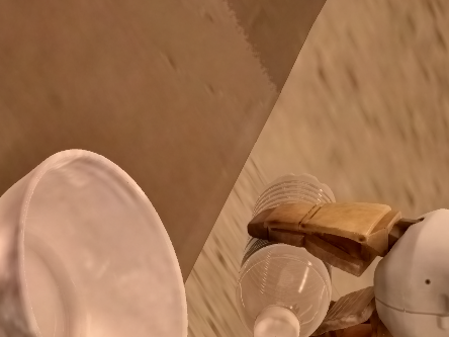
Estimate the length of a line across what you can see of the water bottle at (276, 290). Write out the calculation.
Physical span ~ 6.2 cm
Edge pixels: (236, 281), (329, 303)
Span in the image = sqrt((329 - 236)**2 + (303 - 281)**2) = 96 px
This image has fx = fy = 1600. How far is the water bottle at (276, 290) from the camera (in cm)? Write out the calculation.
Distance = focal length * physical span / span in the image = 1600 * 6.2 / 96 = 103.3 cm
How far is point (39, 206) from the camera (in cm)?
77.9
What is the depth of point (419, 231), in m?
1.00
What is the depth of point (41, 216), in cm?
78.4
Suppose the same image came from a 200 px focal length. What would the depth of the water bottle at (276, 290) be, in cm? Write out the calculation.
Distance = focal length * physical span / span in the image = 200 * 6.2 / 96 = 12.9 cm
